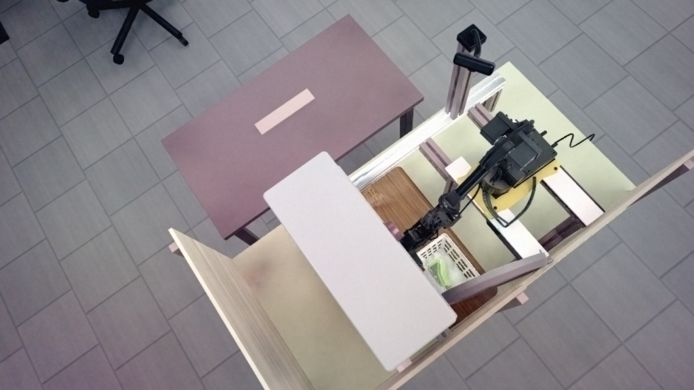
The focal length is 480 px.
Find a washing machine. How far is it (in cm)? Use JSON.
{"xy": [387, 327], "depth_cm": 78.0}
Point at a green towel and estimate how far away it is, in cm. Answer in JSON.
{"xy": [443, 272], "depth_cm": 122.4}
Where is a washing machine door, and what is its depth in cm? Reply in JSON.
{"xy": [511, 271], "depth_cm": 92.5}
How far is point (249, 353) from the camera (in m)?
0.994
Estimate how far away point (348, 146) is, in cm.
154.4
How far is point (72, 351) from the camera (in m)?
2.182
